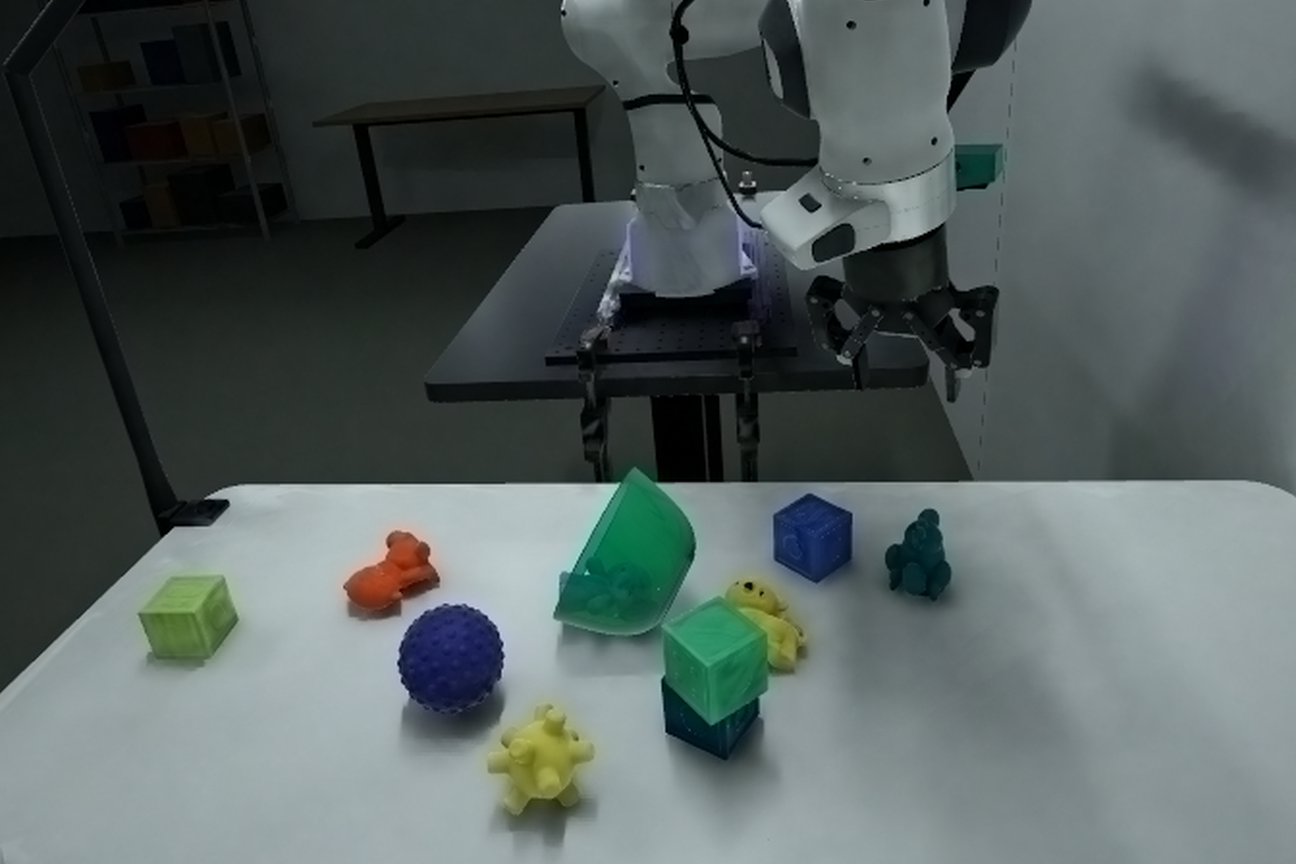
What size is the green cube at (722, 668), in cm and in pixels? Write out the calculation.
True size ≈ 7.4 cm
Opposite edges: (688, 611), (744, 703)
Size in the image = sqrt((744 - 688)^2 + (703 - 611)^2) = 108 px
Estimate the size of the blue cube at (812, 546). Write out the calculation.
True size ≈ 8.7 cm
Opposite edges: (812, 494), (812, 582)
Size in the image = 582 - 494 = 88 px
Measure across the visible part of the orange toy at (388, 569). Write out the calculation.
True size ≈ 8.5 cm
Opposite edges: (345, 590), (429, 550)
Size in the image = sqrt((429 - 345)^2 + (590 - 550)^2) = 93 px
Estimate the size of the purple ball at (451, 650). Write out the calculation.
True size ≈ 8.2 cm
Opposite edges: (451, 606), (451, 713)
Size in the image = 713 - 606 = 107 px
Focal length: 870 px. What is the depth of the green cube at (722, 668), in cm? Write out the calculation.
Distance = focal length * true size / size in the image = 870 * 7.4 / 108 = 59.6 cm
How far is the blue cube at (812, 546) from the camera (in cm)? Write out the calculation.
Distance = focal length * true size / size in the image = 870 * 8.7 / 88 = 86.0 cm
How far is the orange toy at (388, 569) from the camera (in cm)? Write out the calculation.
Distance = focal length * true size / size in the image = 870 * 8.5 / 93 = 79.5 cm
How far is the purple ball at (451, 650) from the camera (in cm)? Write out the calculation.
Distance = focal length * true size / size in the image = 870 * 8.2 / 107 = 66.7 cm
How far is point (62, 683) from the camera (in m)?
0.79
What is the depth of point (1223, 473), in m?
1.03
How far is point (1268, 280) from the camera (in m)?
0.93
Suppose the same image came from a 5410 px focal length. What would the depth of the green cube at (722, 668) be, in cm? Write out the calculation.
Distance = focal length * true size / size in the image = 5410 * 7.4 / 108 = 370.7 cm
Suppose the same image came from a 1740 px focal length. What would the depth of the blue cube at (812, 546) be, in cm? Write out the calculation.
Distance = focal length * true size / size in the image = 1740 * 8.7 / 88 = 172.0 cm
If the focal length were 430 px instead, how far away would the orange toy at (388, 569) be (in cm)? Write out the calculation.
Distance = focal length * true size / size in the image = 430 * 8.5 / 93 = 39.3 cm
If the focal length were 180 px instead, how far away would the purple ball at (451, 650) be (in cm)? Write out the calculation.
Distance = focal length * true size / size in the image = 180 * 8.2 / 107 = 13.8 cm
